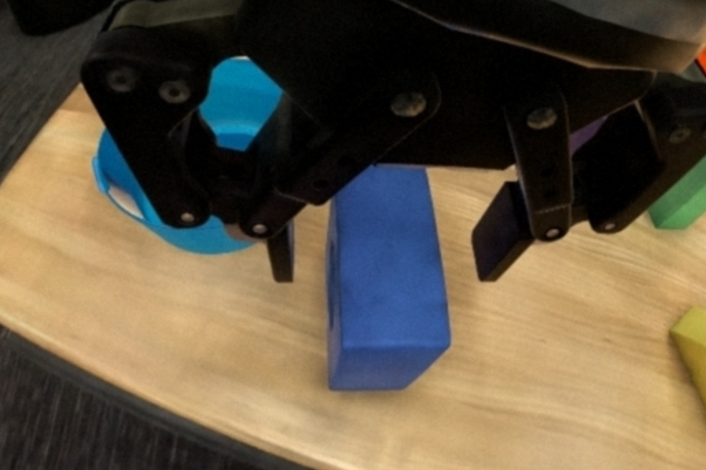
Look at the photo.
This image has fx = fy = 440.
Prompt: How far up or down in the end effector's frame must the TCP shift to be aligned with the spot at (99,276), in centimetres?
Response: 2.2 cm up

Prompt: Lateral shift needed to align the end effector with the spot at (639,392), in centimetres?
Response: 16.4 cm to the right

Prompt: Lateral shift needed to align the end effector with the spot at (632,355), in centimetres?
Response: 16.4 cm to the right

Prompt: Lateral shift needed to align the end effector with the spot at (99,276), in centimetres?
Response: 14.6 cm to the left

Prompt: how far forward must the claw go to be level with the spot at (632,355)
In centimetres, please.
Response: 5.8 cm

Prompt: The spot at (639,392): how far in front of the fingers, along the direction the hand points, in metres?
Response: 0.058 m

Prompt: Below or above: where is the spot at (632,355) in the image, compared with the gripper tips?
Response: below

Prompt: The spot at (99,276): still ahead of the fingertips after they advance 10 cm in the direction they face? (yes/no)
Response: no

